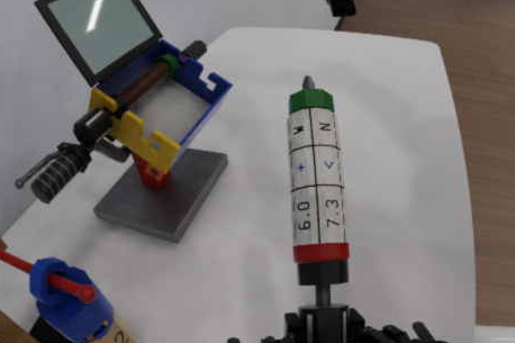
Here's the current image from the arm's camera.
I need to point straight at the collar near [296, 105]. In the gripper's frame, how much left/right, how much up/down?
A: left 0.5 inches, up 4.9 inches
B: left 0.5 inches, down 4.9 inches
A

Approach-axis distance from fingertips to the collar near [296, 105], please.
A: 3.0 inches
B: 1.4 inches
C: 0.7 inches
C

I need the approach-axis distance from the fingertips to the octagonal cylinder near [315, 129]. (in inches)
0.2 inches.

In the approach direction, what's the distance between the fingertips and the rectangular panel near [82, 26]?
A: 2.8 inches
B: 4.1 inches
B

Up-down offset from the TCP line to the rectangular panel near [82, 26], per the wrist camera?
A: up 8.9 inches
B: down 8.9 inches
A

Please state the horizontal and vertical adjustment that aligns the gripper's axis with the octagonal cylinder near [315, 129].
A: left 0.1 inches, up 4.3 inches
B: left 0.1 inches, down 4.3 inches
A

